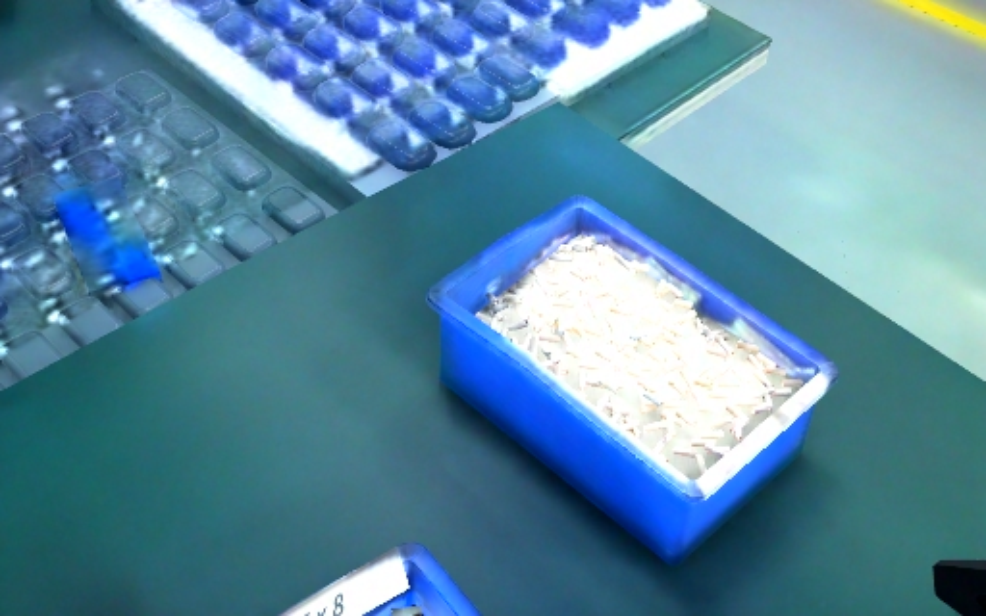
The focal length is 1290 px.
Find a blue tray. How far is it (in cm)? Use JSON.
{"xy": [497, 380], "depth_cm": 61.1}
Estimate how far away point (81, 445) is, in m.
0.621
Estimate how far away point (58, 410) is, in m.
0.636
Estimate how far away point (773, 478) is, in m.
0.611
